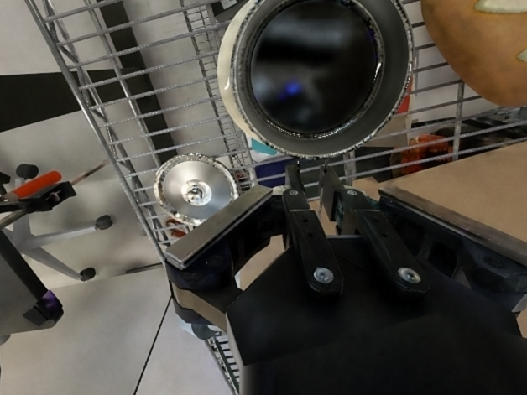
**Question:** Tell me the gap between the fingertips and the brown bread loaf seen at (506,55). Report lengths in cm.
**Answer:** About 17.3 cm.

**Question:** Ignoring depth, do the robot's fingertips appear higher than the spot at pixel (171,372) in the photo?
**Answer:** Yes.

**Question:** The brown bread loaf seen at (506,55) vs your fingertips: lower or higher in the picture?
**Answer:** Higher.

